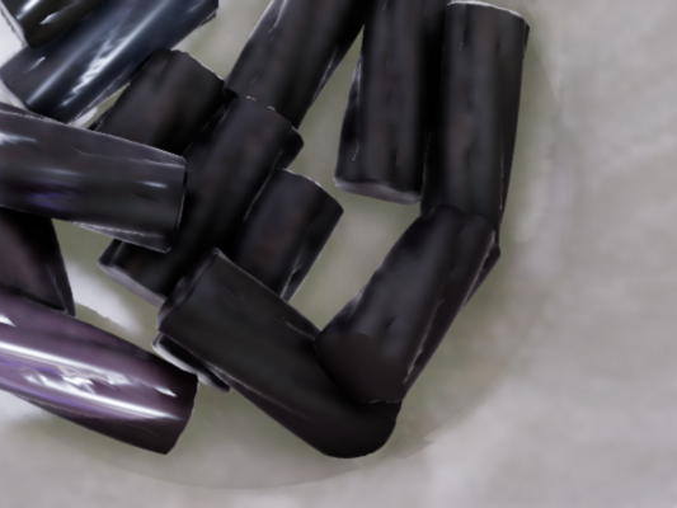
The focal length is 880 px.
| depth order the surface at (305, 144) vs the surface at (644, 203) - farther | The surface at (305, 144). |
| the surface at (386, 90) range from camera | 16.0 cm. |
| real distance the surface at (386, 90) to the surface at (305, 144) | 2.0 cm. |
